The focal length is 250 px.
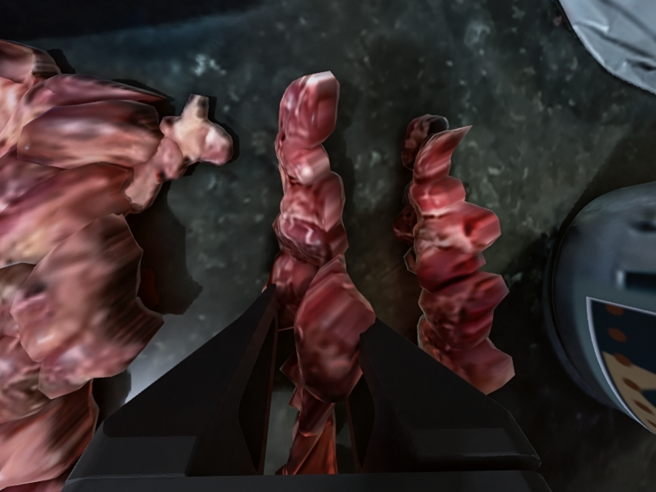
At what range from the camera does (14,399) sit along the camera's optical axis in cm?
6.7

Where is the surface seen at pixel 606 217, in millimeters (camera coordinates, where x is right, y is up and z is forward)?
(144, 15, 147)

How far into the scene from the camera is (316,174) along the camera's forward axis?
0.091m

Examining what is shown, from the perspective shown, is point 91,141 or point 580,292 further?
point 580,292

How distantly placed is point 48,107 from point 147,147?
3.2 cm

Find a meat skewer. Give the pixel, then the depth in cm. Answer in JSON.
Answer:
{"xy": [305, 167], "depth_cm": 8.7}

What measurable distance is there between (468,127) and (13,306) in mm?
170

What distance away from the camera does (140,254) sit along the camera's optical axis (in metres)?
0.088

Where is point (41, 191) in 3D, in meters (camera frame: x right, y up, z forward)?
(-0.097, 0.019, 0.073)

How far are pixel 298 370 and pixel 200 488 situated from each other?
0.265ft

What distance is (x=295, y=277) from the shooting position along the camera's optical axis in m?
0.104

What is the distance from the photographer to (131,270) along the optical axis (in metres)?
0.085

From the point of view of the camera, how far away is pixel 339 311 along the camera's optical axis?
0.070 m

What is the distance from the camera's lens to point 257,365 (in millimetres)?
92

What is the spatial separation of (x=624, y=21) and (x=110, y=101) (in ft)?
0.932

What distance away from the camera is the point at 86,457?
0.034 metres

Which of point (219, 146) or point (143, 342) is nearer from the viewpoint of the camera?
point (143, 342)

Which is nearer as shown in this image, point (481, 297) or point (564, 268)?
point (481, 297)
